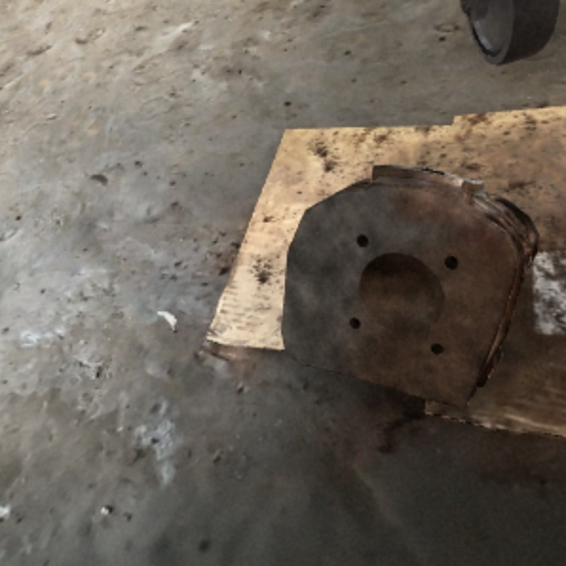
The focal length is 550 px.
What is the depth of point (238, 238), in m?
0.65
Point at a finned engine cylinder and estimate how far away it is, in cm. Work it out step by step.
Location: (443, 293)
Endpoints: (289, 245), (516, 307)
Apparent size = √((516 - 289)² + (307 - 245)²) = 235 px
Real size ≈ 17.3 cm
Depth = focal length × real size / apparent size = 550 × 17.3 / 235 = 40.5 cm
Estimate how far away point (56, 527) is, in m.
0.53
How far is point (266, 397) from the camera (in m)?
0.53
